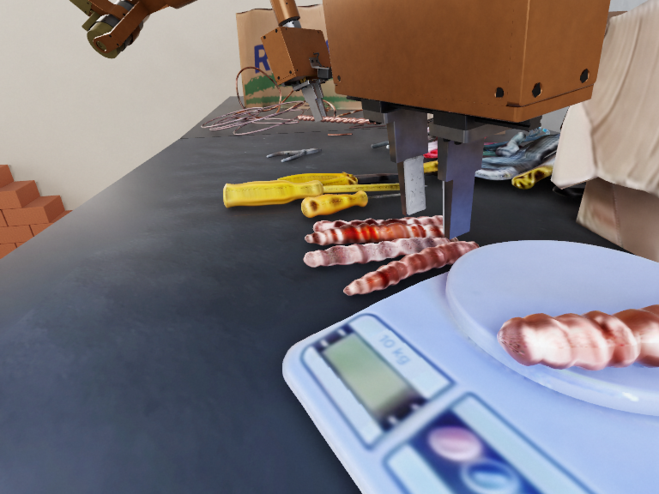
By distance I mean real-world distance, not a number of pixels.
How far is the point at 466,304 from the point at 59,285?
0.967 feet

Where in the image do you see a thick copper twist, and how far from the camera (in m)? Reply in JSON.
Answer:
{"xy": [530, 336], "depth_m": 0.144}

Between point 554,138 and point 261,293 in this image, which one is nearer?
point 261,293

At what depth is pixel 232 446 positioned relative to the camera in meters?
0.171

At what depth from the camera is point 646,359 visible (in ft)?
0.475

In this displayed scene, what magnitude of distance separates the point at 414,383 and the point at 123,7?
0.935m

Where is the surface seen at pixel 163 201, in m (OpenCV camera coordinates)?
(-0.202, -0.056, 0.474)

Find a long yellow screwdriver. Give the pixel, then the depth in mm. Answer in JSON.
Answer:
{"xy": [272, 195], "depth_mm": 433}

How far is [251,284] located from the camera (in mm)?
294

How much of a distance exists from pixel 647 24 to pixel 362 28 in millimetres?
214

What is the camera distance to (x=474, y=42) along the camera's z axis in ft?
0.509

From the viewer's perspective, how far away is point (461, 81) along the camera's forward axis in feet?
0.551

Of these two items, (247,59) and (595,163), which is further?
(247,59)

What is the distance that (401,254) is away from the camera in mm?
325

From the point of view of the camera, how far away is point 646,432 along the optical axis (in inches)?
5.42

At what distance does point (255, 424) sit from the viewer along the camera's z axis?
18.1 centimetres

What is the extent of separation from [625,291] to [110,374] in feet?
0.902

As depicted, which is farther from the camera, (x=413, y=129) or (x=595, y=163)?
(x=595, y=163)

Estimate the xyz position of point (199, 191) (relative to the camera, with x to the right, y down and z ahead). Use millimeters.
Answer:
(-168, -72, 505)
